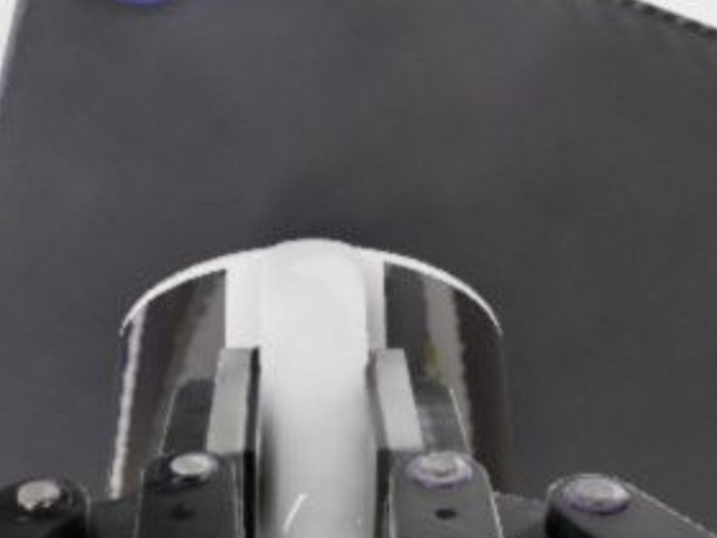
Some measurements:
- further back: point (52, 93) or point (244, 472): point (52, 93)
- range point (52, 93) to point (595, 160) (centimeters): 13.3
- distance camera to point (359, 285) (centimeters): 19.0
